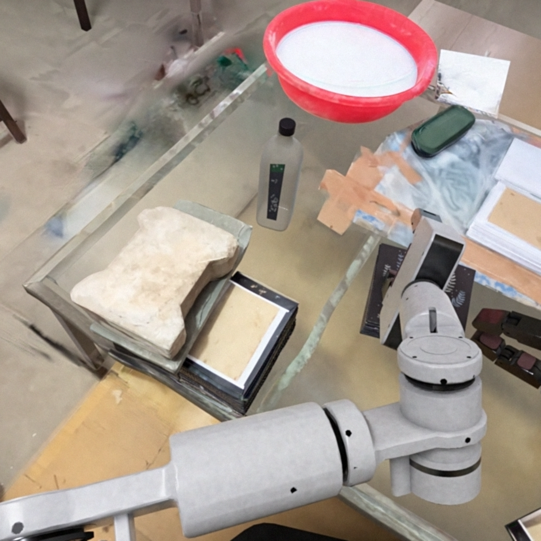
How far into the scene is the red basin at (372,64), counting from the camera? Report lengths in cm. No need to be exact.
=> ~118 centimetres
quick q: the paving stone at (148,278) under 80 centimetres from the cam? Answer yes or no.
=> Yes
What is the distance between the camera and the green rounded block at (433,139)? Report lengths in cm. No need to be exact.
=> ~108 centimetres
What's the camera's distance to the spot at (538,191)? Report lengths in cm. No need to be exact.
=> ~105 centimetres
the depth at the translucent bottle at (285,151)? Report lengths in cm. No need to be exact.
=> ~78 centimetres
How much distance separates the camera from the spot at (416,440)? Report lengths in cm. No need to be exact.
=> ~36 centimetres
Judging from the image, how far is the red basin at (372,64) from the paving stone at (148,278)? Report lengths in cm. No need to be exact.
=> ~88 centimetres
